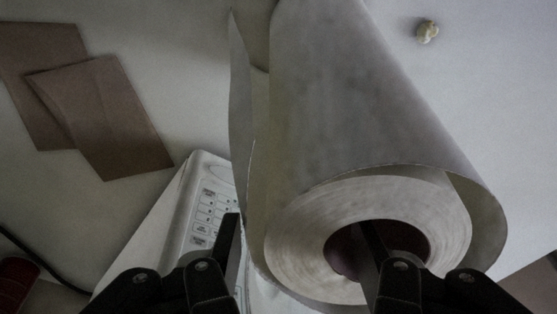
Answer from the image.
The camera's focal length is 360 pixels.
[INFO] closer object to fingertips the spot at pixel x=190, y=6 vs the flat brown rectangle at pixel x=111, y=130: the spot at pixel x=190, y=6
[INFO] the brown napkin at pixel x=26, y=50 sideways distance from gripper: left: 11in
[INFO] the spot at pixel x=416, y=12 sideways distance from gripper: right: 5in
